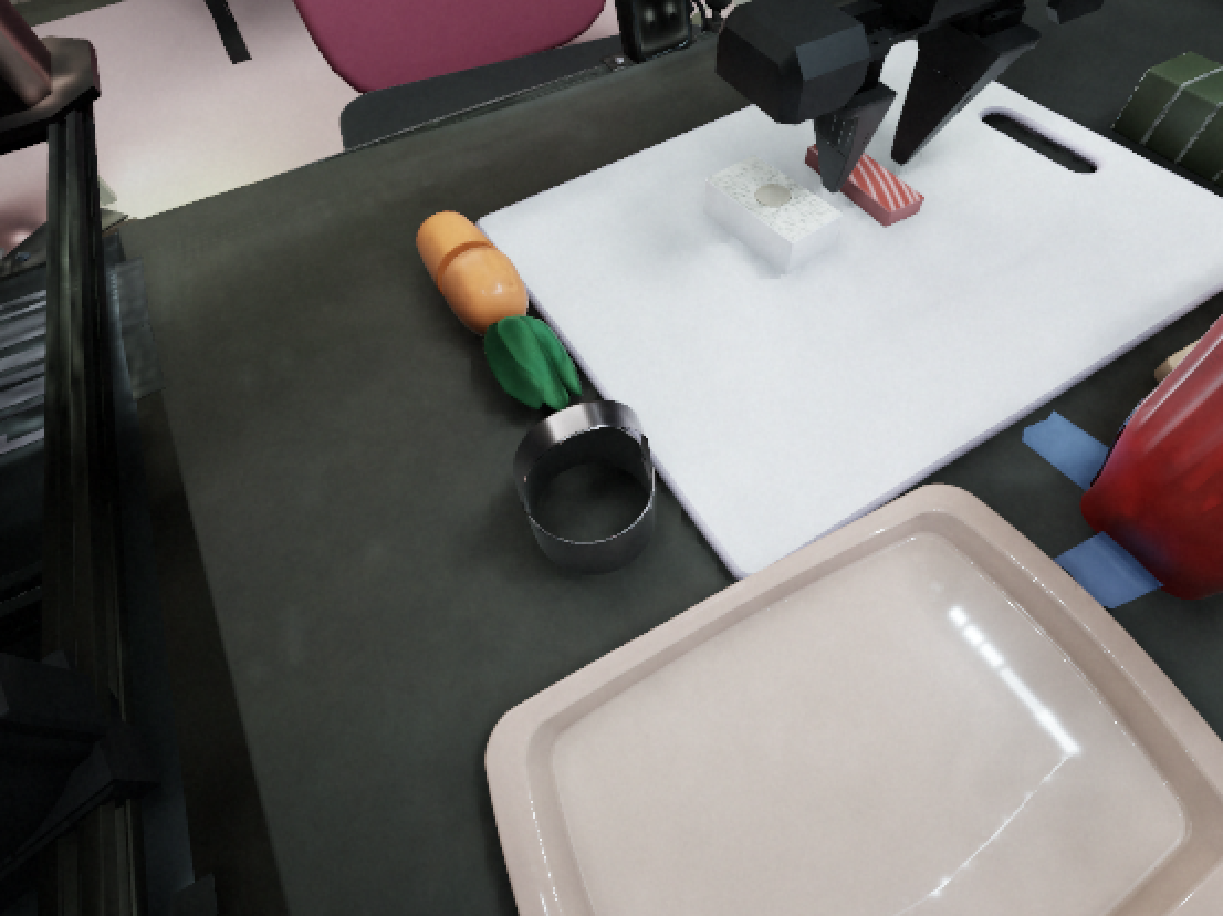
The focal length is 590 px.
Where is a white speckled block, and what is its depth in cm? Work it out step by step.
Position in the image: (775, 202)
Endpoints: (712, 176), (825, 252)
Span in the image = sqrt((825 - 712)**2 + (252 - 176)**2) = 136 px
Physical span ~ 7.7 cm
Distance = focal length * physical span / span in the image = 590 * 7.7 / 136 = 33.4 cm
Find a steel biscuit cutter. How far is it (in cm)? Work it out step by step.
Position in the image: (558, 454)
Endpoints: (522, 506), (654, 473)
Span in the image = sqrt((654 - 522)**2 + (506 - 473)**2) = 136 px
Physical span ~ 5.5 cm
Distance = focal length * physical span / span in the image = 590 * 5.5 / 136 = 23.9 cm
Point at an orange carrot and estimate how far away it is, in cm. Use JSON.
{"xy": [503, 315], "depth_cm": 30.1}
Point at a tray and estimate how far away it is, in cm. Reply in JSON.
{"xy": [715, 906], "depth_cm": 18.7}
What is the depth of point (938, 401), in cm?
27.5
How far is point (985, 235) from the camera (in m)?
0.330
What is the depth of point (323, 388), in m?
0.316
